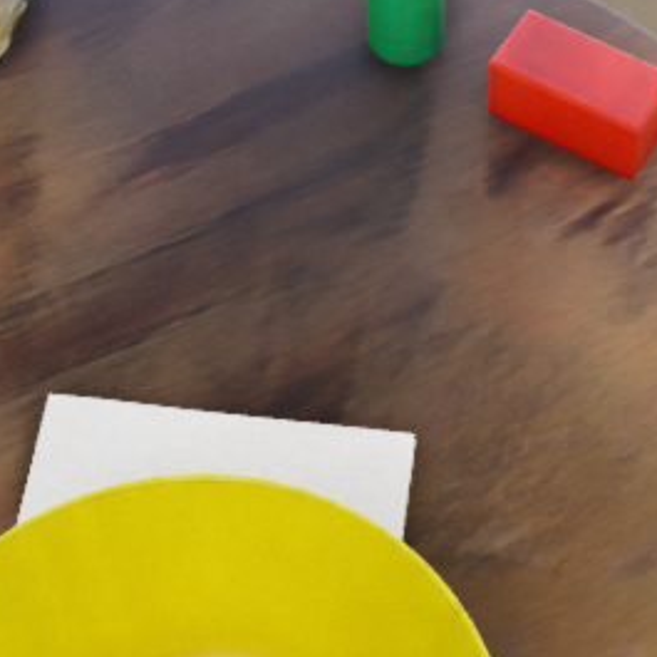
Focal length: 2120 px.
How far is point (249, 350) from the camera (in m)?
0.701
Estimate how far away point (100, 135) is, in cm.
75.2
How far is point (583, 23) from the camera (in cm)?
79.2
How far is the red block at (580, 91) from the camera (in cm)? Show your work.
Actual size ≈ 4.1 cm
Edges: (555, 144), (604, 42)
Size in pixels = √((604 - 555)² + (144 - 42)²) = 113 px
Distance from the camera = focal length · actual size / size in pixels = 2120 · 4.1 / 113 = 76.9 cm
